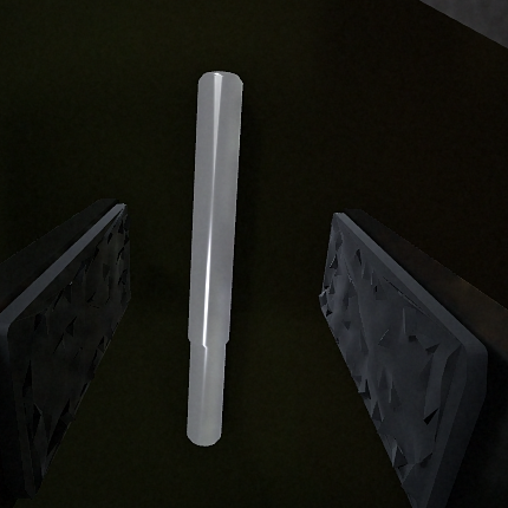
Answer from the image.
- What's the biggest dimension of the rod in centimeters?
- Estimated 8.3 cm.
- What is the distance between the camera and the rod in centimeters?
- Maybe 8.7 cm.
